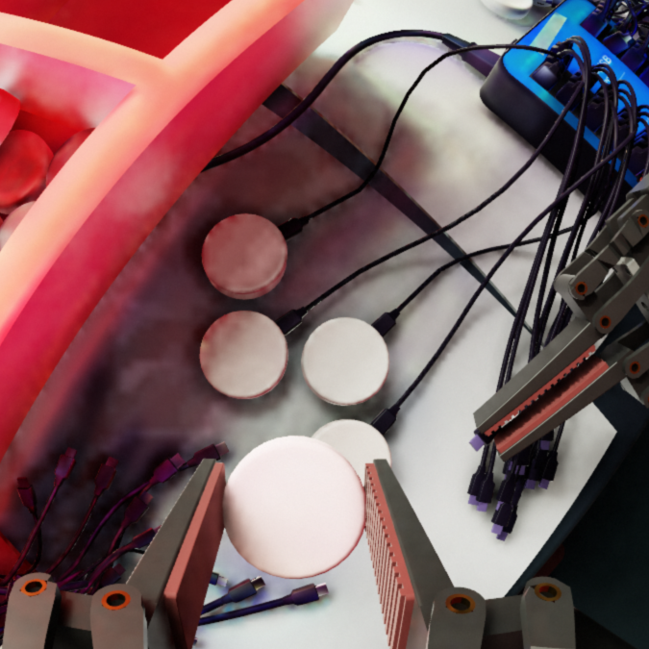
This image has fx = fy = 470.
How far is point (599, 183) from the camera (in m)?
0.224
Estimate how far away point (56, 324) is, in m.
0.196
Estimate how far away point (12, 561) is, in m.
0.253
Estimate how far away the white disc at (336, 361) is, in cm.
25.9
